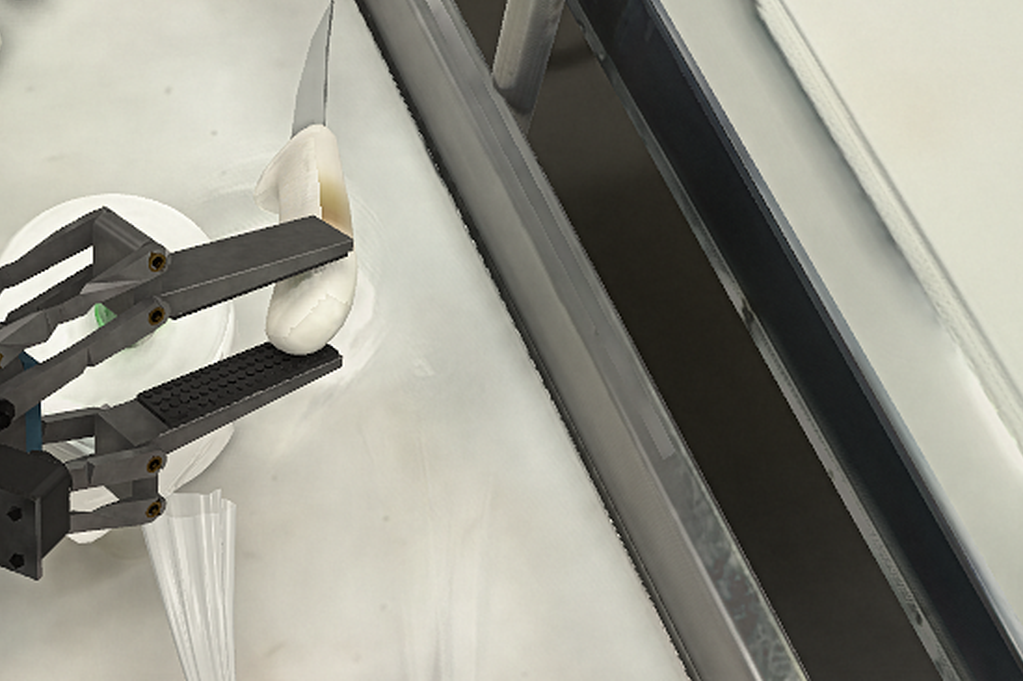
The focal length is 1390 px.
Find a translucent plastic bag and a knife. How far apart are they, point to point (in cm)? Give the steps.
Translucent plastic bag: pixel (183, 568), depth ≈ 56.9 cm
Knife: pixel (279, 190), depth ≈ 54.8 cm
Difference in the image plane ≈ 16.0 cm
Depth difference = 56.9 − 54.8 = 2.1 cm
Straight-line distance = √(difference in the image plane² + depth difference²) = √(16.0² + 2.1²) = 16.1 cm
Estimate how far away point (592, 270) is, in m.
0.733
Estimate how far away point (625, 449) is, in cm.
73.2
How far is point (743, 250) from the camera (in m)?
0.831
